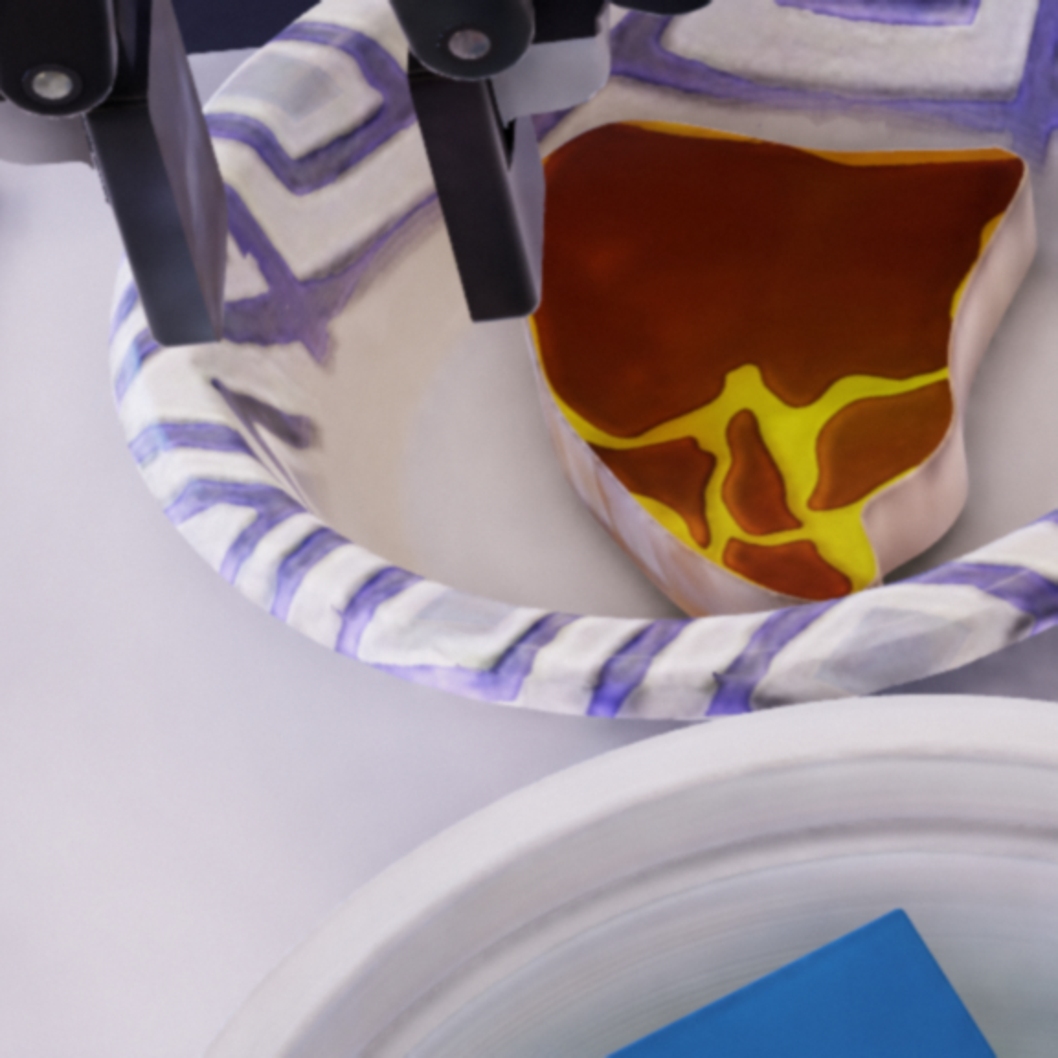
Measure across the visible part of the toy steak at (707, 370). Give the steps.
Real span: about 5.4 cm
Endpoints: (531, 356), (969, 392)
Span in pixels = sqrt((969 - 531)^2 + (392 - 356)^2) = 439 px
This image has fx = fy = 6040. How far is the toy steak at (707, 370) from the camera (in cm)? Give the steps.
Depth = focal length * real span / span in pixels = 6040 * 5.4 / 439 = 74.3 cm
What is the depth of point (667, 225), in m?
0.765
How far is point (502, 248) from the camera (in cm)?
60.1
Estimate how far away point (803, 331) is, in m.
0.747
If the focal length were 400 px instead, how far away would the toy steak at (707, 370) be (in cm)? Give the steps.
Depth = focal length * real span / span in pixels = 400 * 5.4 / 439 = 4.9 cm
